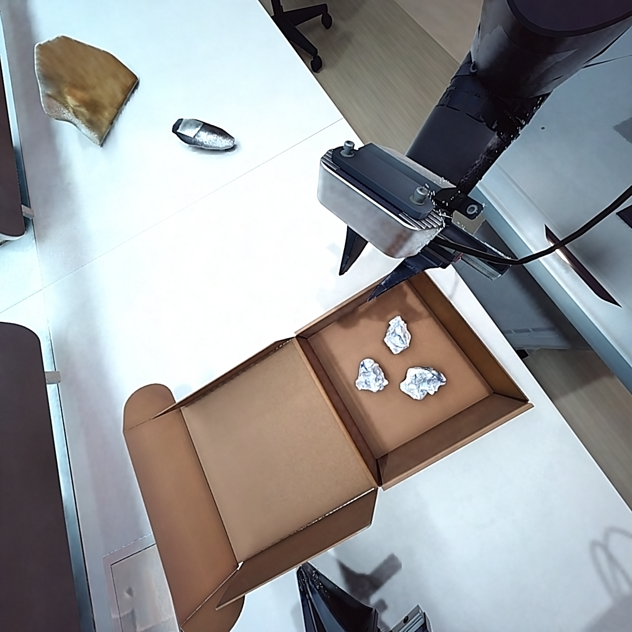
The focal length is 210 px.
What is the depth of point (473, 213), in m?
0.154
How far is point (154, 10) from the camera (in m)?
0.580
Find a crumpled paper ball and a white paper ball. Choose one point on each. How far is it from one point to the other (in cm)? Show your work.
Crumpled paper ball: pixel (414, 382), depth ≈ 28.9 cm
White paper ball: pixel (375, 378), depth ≈ 28.7 cm
Difference in the image plane ≈ 5.2 cm
Depth difference = 28.9 − 28.7 = 0.2 cm
Distance = √(difference in the image plane² + depth difference²) = √(5.2² + 0.2²) = 5.2 cm
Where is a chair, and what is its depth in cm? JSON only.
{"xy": [310, 47], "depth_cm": 135.0}
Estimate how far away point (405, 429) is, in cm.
29.2
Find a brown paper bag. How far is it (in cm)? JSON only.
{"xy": [96, 94], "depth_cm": 48.9}
